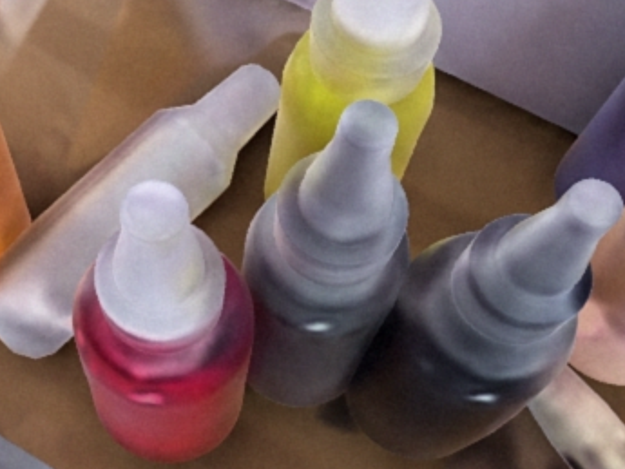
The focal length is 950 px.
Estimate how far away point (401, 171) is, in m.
0.211
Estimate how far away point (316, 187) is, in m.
0.150
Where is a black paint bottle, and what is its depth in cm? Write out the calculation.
Position in the image: (439, 368)
Endpoints: (391, 309), (517, 413)
Apparent size = sqrt((517 - 391)**2 + (413 - 309)**2) = 163 px
True size ~ 3.1 cm
Distance = focal length * true size / apparent size = 950 * 3.1 / 163 = 18.1 cm
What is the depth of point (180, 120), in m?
0.232
